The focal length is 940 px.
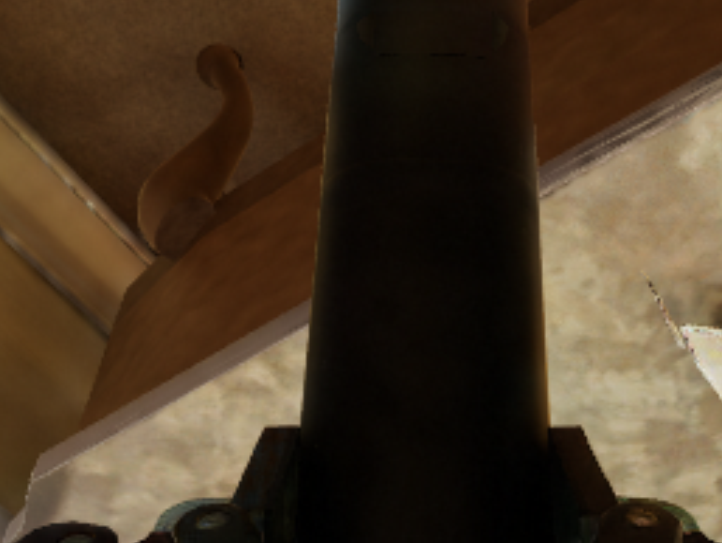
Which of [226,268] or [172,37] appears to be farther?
[172,37]

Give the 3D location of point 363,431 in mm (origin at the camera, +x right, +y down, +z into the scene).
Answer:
(1, 29, 168)

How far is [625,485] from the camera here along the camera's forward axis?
1.562 ft

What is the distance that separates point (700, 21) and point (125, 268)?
69.9 centimetres

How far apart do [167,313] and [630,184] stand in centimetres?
34.5

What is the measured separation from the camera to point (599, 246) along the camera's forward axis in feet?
1.297

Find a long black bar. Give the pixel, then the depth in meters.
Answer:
(386, 496), 0.161 meters

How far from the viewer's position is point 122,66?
952 millimetres

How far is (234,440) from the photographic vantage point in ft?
1.491

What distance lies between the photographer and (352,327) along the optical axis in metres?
0.179

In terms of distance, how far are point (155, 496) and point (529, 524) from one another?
1.140ft

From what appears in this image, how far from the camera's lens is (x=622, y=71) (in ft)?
1.601

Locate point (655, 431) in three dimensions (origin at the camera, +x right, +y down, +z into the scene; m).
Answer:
(0.146, 0.080, 0.456)

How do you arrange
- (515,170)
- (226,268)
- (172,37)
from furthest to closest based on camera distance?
(172,37) > (226,268) > (515,170)

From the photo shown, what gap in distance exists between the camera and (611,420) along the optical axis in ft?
1.480

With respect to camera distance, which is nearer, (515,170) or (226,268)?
(515,170)

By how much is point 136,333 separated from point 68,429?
0.218 meters

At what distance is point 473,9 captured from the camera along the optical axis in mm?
218
